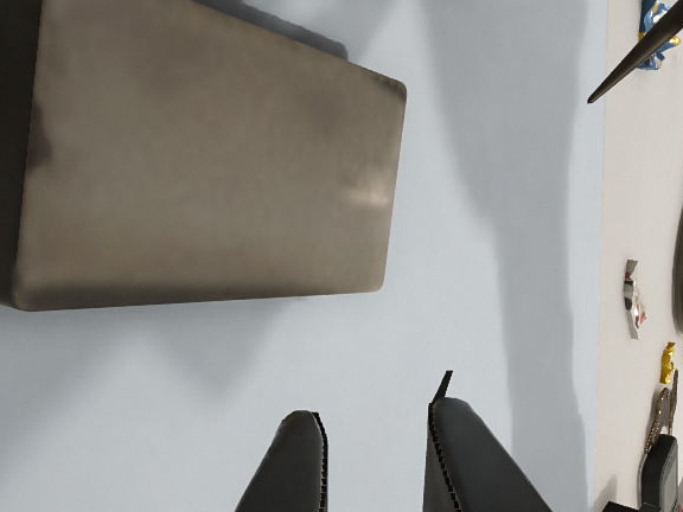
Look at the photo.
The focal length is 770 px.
Tell which is farther away: the crumpled wrapper at <631, 301> or the sharpening stone at <253, 161>. -> the crumpled wrapper
Need to know the nearer one: the spot at <69, 190> or the black handled chisel at <675, 24>. -> the spot at <69, 190>
Distance from camera: which is greater, the spot at <119, 93> or the spot at <280, 375>? -> the spot at <280, 375>
Who's farther from the camera here, the spot at <7, 174> or the spot at <254, 442>? -> the spot at <254, 442>
